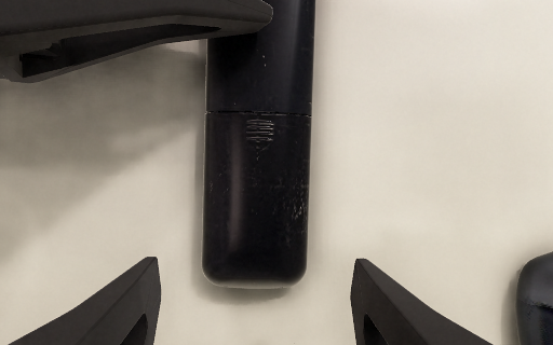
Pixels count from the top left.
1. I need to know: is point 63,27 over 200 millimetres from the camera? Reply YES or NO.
NO.
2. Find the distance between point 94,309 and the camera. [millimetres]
79 millimetres.
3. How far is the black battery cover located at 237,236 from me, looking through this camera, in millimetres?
142 millimetres.
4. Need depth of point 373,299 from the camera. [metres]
0.096 metres.
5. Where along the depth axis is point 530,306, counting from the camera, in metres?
0.155 metres.
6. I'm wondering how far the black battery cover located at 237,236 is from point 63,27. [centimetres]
8.0 centimetres.
